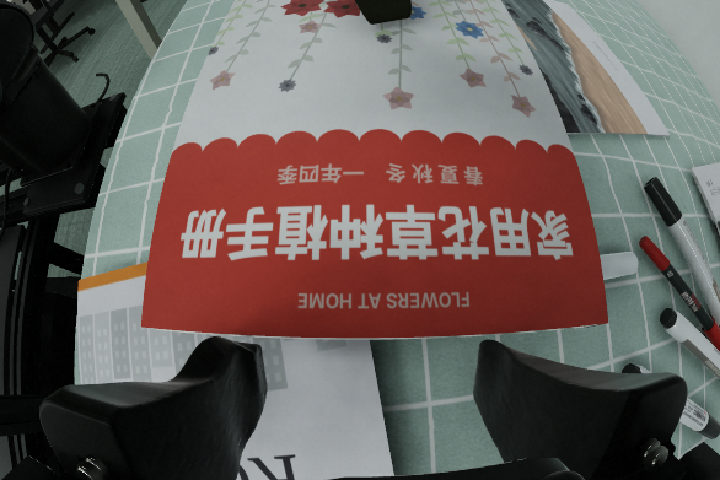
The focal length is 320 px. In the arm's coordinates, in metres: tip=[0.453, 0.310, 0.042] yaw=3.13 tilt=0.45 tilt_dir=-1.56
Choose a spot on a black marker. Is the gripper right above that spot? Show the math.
Black marker: pixel (697, 308)
Going straight down, the gripper lands at: (367, 362)
Gap right in the picture: about 0.245 m
Gap up in the picture: about 0.010 m
Picture right, in the arm's axes = (cos(yaw), sin(yaw)) = (cos(3.13), sin(3.13)) = (-1.000, 0.012)
Picture up, in the arm's axes = (-sin(yaw), cos(yaw)) = (-0.012, -1.000)
Move = gap right * picture right + gap up * picture up = 0.245 * (-1.000, 0.012) + 0.010 * (-0.012, -1.000) = (-0.245, -0.007) m
New position = tip + move = (0.453, 0.310) + (-0.245, -0.007) = (0.208, 0.303) m
Length of the move = sqrt((-0.245)^2 + (-0.007)^2) = 0.245 m
Lined up (within 0.02 m)? 0.245 >= 0.02, so no
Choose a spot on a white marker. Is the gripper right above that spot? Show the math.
White marker: pixel (687, 338)
Going straight down, the gripper lands at: (367, 362)
Gap right in the picture: about 0.219 m
Gap up in the picture: about -0.008 m (as if seen from straight overhead; perspective puts the point's pixel above the landing spot)
Picture right, in the arm's axes = (cos(yaw), sin(yaw)) = (cos(3.13), sin(3.13)) = (-1.000, 0.012)
Picture up, in the arm's axes = (-sin(yaw), cos(yaw)) = (-0.012, -1.000)
Move = gap right * picture right + gap up * picture up = 0.219 * (-1.000, 0.012) + (-0.008) * (-0.012, -1.000) = (-0.219, 0.011) m
New position = tip + move = (0.453, 0.310) + (-0.219, 0.011) = (0.234, 0.321) m
Length of the move = sqrt((-0.219)^2 + 0.011^2) = 0.219 m
Lined up (within 0.02 m)? 0.219 >= 0.02, so no
